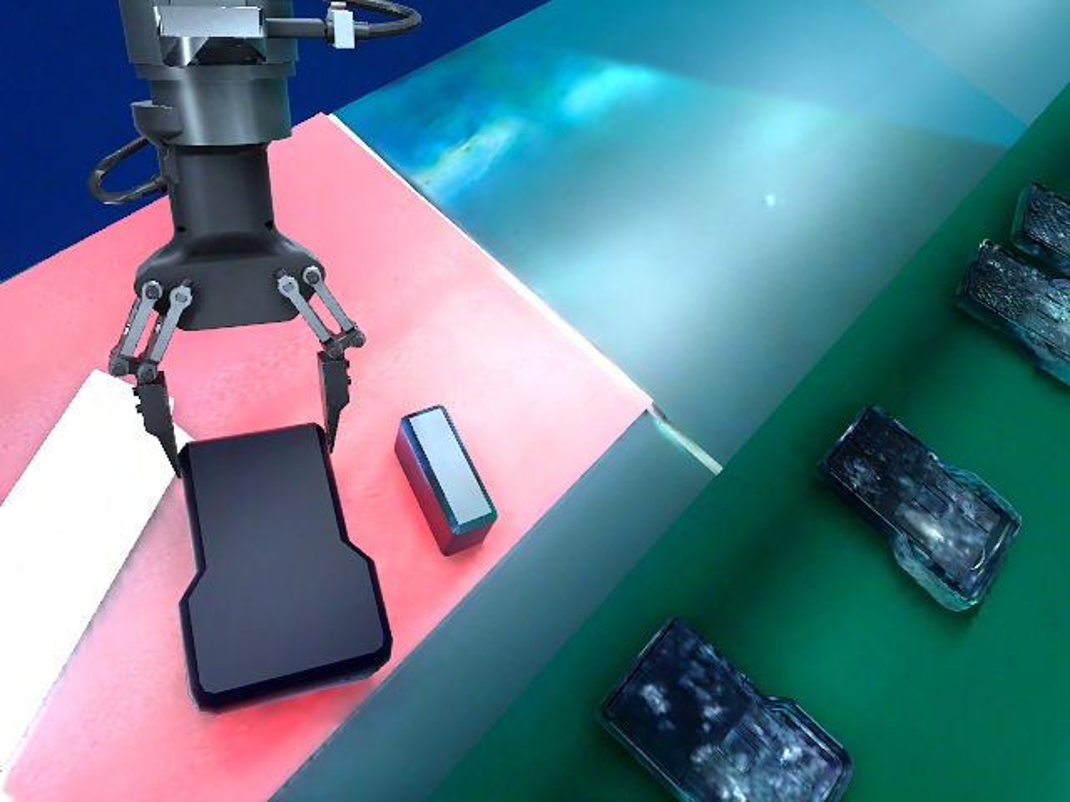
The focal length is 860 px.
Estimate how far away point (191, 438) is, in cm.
53.9
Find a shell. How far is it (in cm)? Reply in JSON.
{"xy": [288, 590], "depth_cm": 44.5}
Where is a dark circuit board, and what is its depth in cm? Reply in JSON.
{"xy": [739, 742], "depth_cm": 52.3}
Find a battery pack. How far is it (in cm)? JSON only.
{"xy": [417, 451], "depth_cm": 53.3}
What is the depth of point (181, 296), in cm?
42.6
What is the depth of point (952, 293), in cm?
79.8
